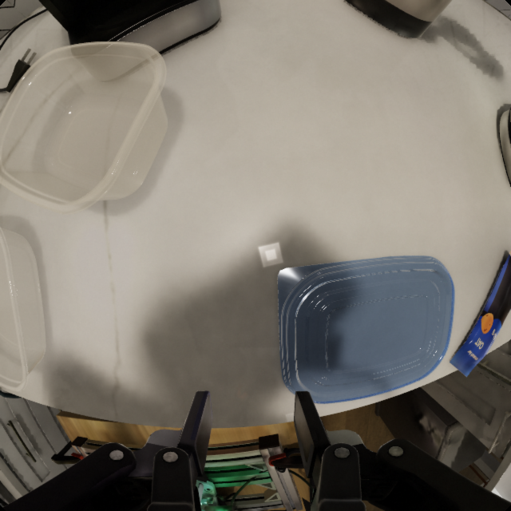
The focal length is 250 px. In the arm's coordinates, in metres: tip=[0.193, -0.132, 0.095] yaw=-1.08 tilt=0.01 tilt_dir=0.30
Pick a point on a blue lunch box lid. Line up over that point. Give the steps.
Blue lunch box lid: at (356, 318)
Going straight down, the gripper lands at: (255, 351)
Offset right in the image ≈ 0.074 m
Offset up in the image ≈ 0.024 m
Image right, in the arm's axes = (cos(yaw), sin(yaw)) = (cos(-1.08), sin(-1.08)) = (0.471, -0.882)
Image up, in the arm's axes = (-sin(yaw), cos(yaw)) = (0.882, 0.471)
Move = offset right × image right + offset up × image up = 0.074 × (0.471, -0.882) + 0.024 × (0.882, 0.471) = (0.056, -0.054) m
Goal = tip + move = (0.193, -0.132) + (0.056, -0.054) = (0.249, -0.186) m
Length of the move = √(0.056² + (-0.054)²) = 0.078 m
Lined up to begin with (within 0.02 m)? 0.078 ≥ 0.02, so no
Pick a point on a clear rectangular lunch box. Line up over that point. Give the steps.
Clear rectangular lunch box: at (51, 128)
Going straight down, the gripper lands at: (255, 351)
Offset right in the image ≈ -0.188 m
Offset up in the image ≈ 0.188 m
Image right, in the arm's axes = (cos(yaw), sin(yaw)) = (cos(-1.08), sin(-1.08)) = (0.471, -0.882)
Image up, in the arm's axes = (-sin(yaw), cos(yaw)) = (0.882, 0.471)
Move = offset right × image right + offset up × image up = -0.188 × (0.471, -0.882) + 0.188 × (0.882, 0.471) = (0.077, 0.254) m
Goal = tip + move = (0.193, -0.132) + (0.077, 0.254) = (0.270, 0.122) m
Length of the move = √(0.077² + 0.254²) = 0.265 m
Lined up to begin with (within 0.02 m)? 0.265 ≥ 0.02, so no
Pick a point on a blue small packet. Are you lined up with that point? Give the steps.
Blue small packet: at (490, 323)
Going straight down, the gripper lands at: (255, 351)
Offset right in the image ≈ 0.236 m
Offset up in the image ≈ 0.002 m
Image right, in the arm's axes = (cos(yaw), sin(yaw)) = (cos(-1.08), sin(-1.08)) = (0.471, -0.882)
Image up, in the arm's axes = (-sin(yaw), cos(yaw)) = (0.882, 0.471)
Move = offset right × image right + offset up × image up = 0.236 × (0.471, -0.882) + 0.002 × (0.882, 0.471) = (0.113, -0.207) m
Goal = tip + move = (0.193, -0.132) + (0.113, -0.207) = (0.306, -0.339) m
Length of the move = √(0.113² + (-0.207)²) = 0.236 m
Lined up (within 0.02 m)? 0.236 ≥ 0.02, so no
